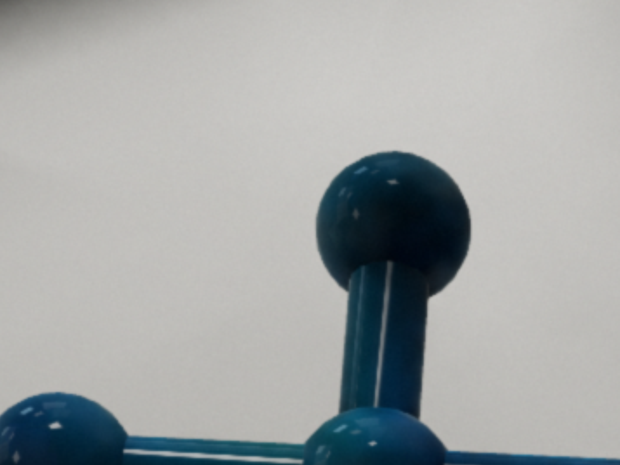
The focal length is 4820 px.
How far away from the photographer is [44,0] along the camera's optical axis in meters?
0.56

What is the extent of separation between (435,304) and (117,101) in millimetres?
46

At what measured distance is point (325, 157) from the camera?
54.8 cm

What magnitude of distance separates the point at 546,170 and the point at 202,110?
40 millimetres

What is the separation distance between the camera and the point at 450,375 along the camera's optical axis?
0.53 meters

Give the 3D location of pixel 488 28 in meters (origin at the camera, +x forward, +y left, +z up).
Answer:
(0.560, -0.021, 0.024)

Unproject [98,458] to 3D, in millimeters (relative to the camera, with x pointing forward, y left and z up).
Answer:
(374, 16, -18)

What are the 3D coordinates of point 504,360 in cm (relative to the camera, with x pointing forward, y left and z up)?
(53.0, -2.1, -1.4)

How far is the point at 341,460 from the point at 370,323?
0.049 ft

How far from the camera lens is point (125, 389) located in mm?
527

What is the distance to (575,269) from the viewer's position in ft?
1.76

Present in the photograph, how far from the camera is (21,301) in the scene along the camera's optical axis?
535 mm

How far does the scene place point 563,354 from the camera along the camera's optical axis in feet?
1.74

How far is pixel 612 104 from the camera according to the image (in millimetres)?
553

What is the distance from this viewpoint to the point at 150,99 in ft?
1.81

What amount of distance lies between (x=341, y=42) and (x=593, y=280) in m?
0.04
